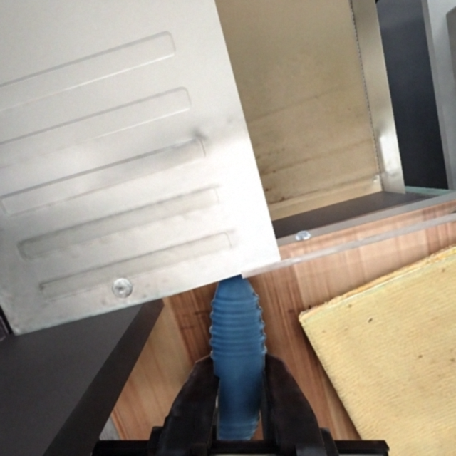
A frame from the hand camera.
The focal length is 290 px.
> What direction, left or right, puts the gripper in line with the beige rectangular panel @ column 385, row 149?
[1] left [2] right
[2]
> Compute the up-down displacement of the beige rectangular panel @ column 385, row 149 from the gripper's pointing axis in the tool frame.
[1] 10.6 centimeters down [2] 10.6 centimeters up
[2]
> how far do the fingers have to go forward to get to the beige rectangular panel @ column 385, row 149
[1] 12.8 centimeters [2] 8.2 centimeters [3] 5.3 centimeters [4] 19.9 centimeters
[2]
